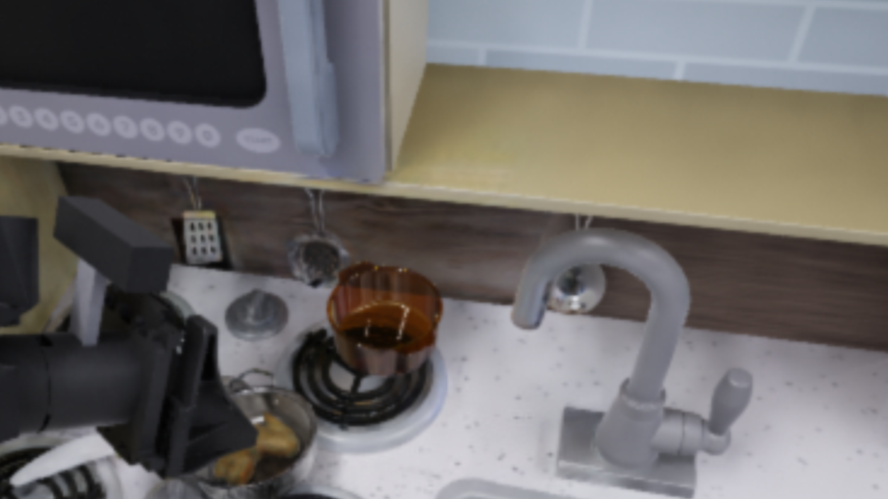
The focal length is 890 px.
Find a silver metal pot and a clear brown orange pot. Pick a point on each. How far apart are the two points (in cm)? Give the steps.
Silver metal pot: at (281, 478), depth ≈ 59.6 cm
Clear brown orange pot: at (383, 301), depth ≈ 71.8 cm
Difference across the image ≈ 14.6 cm
Depth difference = 71.8 - 59.6 = 12.2 cm
Total distance = √(difference across the image² + depth difference²) = √(14.6² + 12.2²) = 19.0 cm
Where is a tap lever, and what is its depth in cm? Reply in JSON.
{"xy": [729, 393], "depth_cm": 54.7}
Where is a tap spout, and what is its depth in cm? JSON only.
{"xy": [545, 257], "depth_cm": 51.4}
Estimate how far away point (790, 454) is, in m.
0.622
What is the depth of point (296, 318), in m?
0.744
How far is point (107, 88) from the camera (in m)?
0.483
